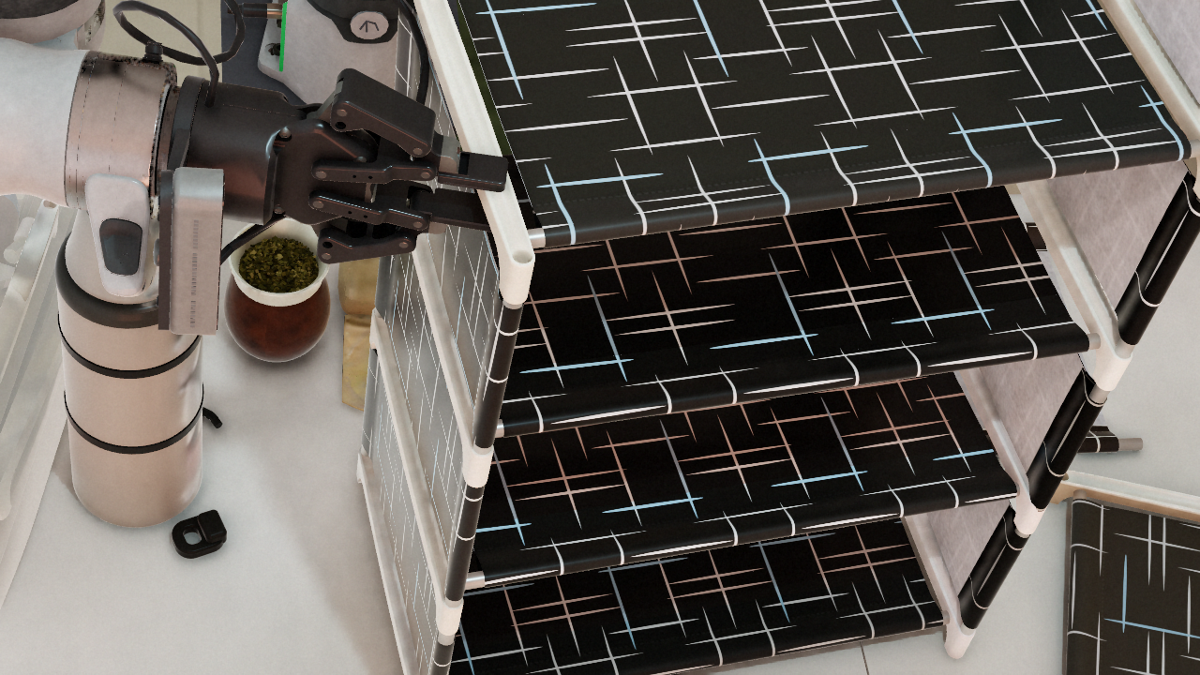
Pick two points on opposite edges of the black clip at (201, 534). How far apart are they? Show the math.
True size ≈ 4.3 cm
Endpoints: (173, 546), (224, 525)
Apparent size = √((224 − 173)² + (546 − 525)²) = 55 px
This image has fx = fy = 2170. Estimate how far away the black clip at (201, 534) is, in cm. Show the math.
Distance = focal length × true size ÷ apparent size = 2170 × 4.3 ÷ 55 = 169.7 cm
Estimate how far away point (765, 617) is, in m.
1.71
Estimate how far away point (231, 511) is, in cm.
173.8
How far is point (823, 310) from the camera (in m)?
1.45
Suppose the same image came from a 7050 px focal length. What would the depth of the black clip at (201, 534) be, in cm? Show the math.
Distance = focal length × true size ÷ apparent size = 7050 × 4.3 ÷ 55 = 551.2 cm
